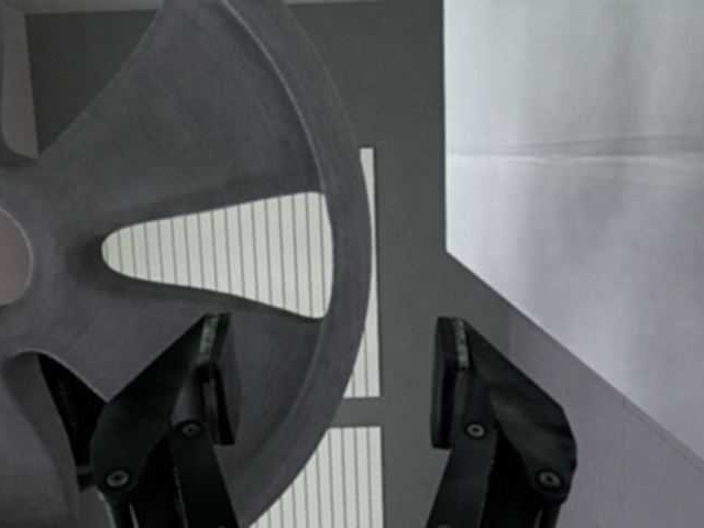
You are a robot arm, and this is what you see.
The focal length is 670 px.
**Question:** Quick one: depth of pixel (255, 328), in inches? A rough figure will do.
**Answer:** 11 in

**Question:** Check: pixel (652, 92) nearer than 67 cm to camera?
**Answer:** yep

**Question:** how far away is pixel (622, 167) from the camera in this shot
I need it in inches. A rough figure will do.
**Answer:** 16 in

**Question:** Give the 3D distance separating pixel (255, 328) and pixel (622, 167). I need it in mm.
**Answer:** 256 mm

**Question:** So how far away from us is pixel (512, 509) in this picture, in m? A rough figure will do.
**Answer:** 0.11 m

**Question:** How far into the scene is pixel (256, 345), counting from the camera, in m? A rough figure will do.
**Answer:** 0.28 m

